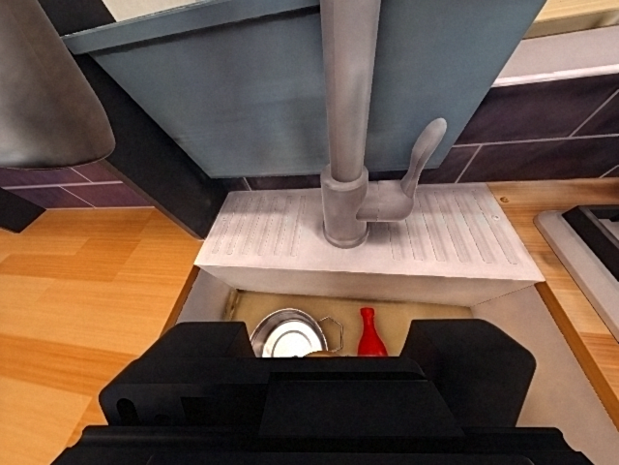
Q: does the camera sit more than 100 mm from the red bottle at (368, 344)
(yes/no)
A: Yes.
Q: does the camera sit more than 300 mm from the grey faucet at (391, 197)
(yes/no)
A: No.
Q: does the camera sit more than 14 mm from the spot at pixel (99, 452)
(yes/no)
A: Yes.
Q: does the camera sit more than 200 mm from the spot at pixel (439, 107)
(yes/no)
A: No.
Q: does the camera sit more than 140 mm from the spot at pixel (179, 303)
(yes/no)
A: Yes.
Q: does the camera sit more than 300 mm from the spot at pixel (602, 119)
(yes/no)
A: No.
